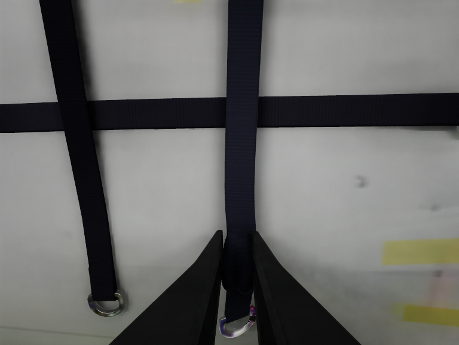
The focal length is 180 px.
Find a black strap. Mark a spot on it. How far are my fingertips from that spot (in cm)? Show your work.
Where the fingertips would meet: pixel (237, 238), depth ≈ 10.7 cm
Black strap: pixel (249, 48), depth ≈ 9.0 cm
Forward = object depth - fingertip depth = 9.0 - 10.7 = -1.7 cm
Right of the fingertips ≈ 0.5 cm
Down from the fingertips ≈ -9.9 cm
Distance = sqrt(forward^2 + right^2 + down^2) = sqrt((-1.7)^2 + 0.5^2 + (-9.9)^2) = 10.1 cm
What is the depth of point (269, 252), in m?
0.08
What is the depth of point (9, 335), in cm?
14.2
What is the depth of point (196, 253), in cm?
12.2
